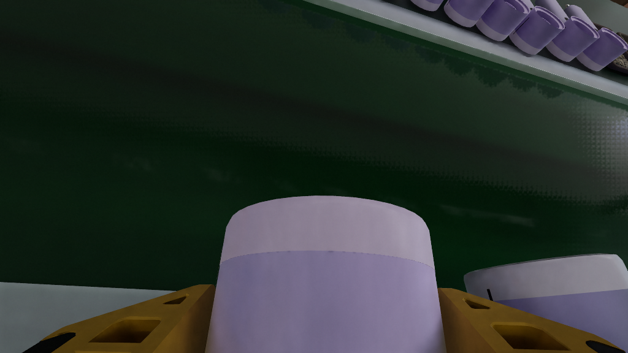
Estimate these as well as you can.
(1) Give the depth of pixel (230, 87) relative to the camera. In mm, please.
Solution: 330mm.
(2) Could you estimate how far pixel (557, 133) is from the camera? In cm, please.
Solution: 49.4cm.
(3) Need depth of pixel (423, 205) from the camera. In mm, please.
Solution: 341mm.
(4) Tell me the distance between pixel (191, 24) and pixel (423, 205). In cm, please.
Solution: 34.5cm.
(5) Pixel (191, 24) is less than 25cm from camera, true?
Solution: No.
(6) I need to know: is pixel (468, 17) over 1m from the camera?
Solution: No.
